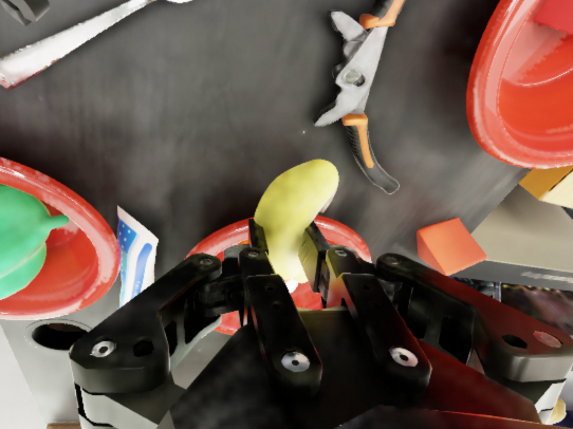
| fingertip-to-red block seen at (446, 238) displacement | right by 19.0 centimeters, down by 6.6 centimeters, forward by 12.3 centimeters |
